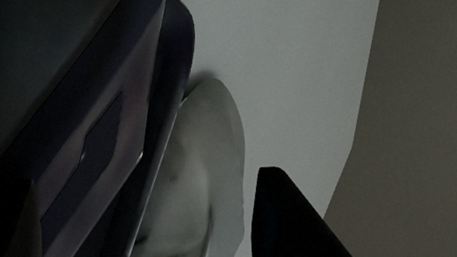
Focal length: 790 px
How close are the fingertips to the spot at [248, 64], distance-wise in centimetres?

16.2 centimeters.

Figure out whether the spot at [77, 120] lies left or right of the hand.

Left.

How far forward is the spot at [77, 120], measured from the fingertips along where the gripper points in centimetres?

1.7 centimeters.

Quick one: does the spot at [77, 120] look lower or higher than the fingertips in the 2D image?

Higher.

